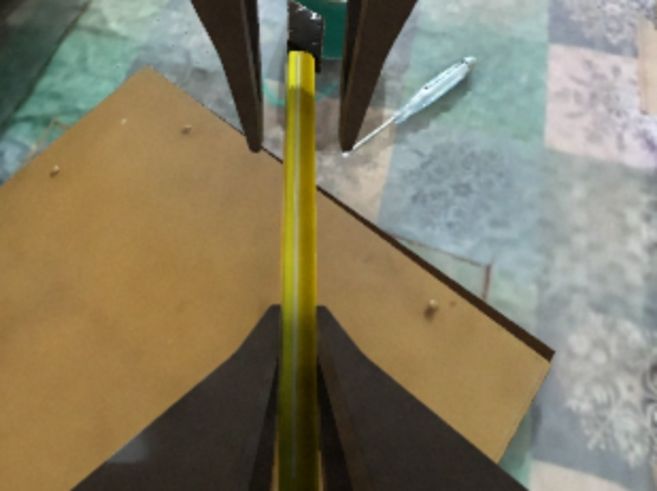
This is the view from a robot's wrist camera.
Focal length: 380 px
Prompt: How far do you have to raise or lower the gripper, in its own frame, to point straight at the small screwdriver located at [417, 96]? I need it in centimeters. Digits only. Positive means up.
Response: 4.1

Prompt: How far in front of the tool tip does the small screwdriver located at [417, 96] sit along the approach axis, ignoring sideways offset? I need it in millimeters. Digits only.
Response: 175

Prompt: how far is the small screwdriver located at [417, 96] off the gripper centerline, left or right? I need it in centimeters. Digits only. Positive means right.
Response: 8.0

